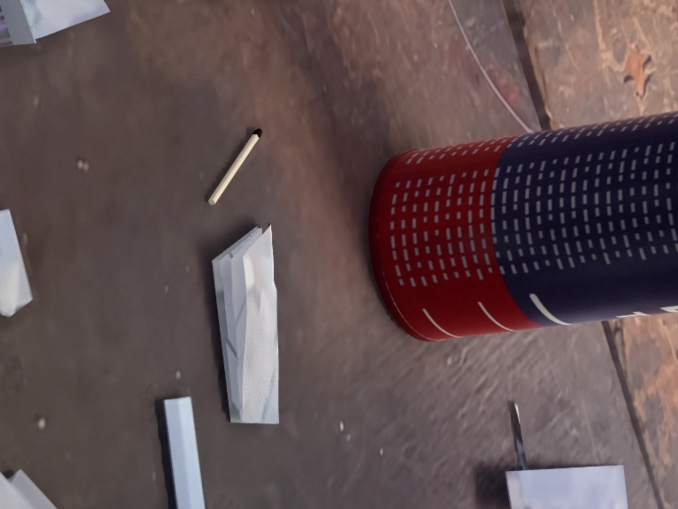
How far is the folded white strip near (252, 305) from me, looking through this camera in centimetres? 111.6 centimetres.
Where along the depth axis is the pale wooden match near (222, 186), counting from the camera in centimetres? 112.4 centimetres.
Depth estimate for the spot at (254, 322), please. Use centimetres. 111.8 centimetres.
If you measured straight from the loose white strip near (178, 415) to the folded white strip near (252, 305) with a ruler, what would you get in centimetres? 4.7 centimetres.
Please tell me the depth of the loose white strip near (178, 415) as seen from the camera. Use centimetres. 109.1 centimetres.
